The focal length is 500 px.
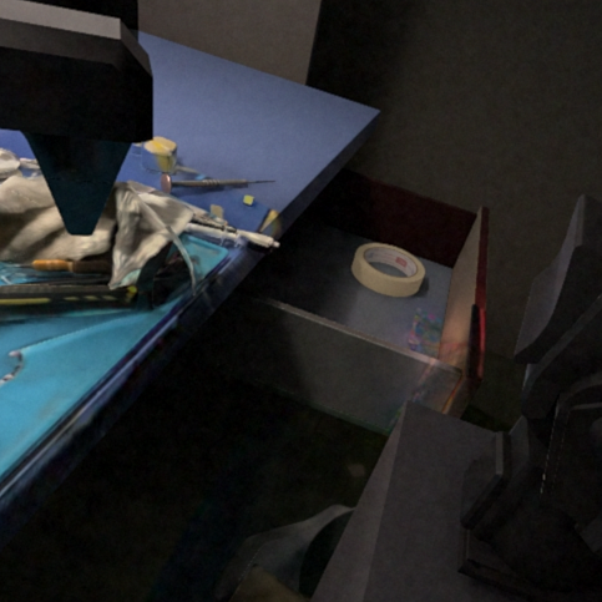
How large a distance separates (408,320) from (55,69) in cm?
55.0

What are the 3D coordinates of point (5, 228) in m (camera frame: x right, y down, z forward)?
(-0.176, -0.041, 0.313)

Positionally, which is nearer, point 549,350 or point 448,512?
point 549,350

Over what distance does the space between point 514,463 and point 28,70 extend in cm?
21.4

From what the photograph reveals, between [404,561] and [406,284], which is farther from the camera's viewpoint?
[406,284]

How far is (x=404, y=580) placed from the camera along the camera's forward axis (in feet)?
0.660

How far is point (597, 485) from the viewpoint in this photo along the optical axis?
14.8 centimetres

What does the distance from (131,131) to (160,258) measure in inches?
6.59

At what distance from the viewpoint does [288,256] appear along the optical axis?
723 mm

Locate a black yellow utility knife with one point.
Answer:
(23, 302)

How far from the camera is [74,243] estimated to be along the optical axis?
0.315 meters

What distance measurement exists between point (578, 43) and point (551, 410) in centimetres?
138.4

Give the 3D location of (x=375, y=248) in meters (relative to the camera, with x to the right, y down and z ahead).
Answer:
(0.113, -0.075, 0.746)

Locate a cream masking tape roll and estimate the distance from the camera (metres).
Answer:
[401,289], 0.686 metres

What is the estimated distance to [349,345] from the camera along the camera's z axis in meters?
0.445

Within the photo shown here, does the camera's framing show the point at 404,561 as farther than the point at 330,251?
No

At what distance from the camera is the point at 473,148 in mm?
1417

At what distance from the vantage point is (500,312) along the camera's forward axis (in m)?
1.619

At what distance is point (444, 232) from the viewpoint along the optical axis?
0.774 m
